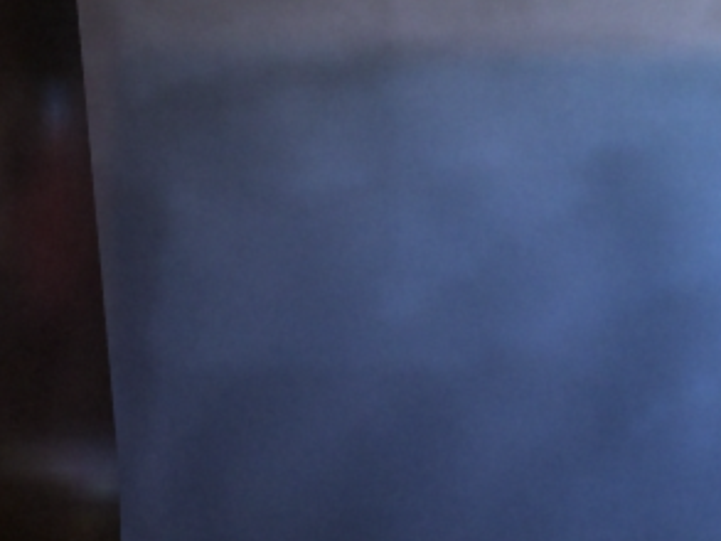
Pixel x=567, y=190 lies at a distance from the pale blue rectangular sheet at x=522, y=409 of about 2.2 centimetres.
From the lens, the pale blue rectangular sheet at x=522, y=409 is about 12.5 centimetres away.
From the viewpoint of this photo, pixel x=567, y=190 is 12.6 centimetres away.
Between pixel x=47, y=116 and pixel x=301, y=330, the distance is 3.6 centimetres.
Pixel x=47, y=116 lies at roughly 13.5 centimetres from the camera.
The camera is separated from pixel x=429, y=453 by 12.5 centimetres.
